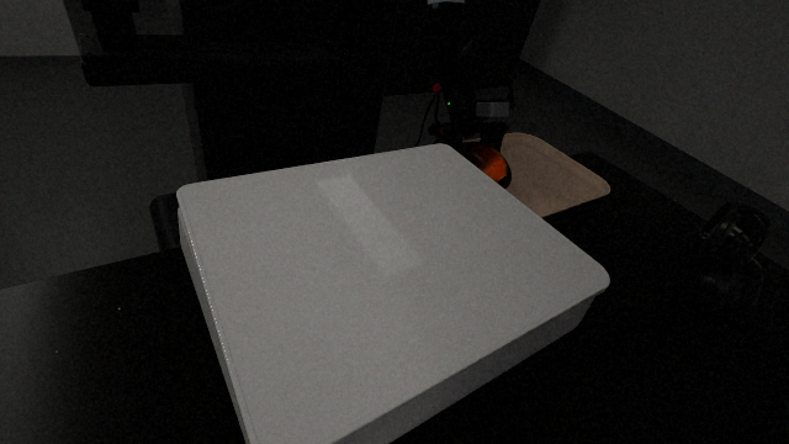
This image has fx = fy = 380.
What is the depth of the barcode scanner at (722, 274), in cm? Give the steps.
Physical size ≈ 15.5 cm
Edge pixels: (690, 313), (769, 218)
Size in pixels = √((769 − 690)² + (313 − 218)²) = 124 px
Distance = focal length × physical size ÷ size in pixels = 380 × 15.5 ÷ 124 = 47.5 cm
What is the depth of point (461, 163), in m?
0.543
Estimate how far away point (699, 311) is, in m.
0.527
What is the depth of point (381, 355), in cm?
29.1
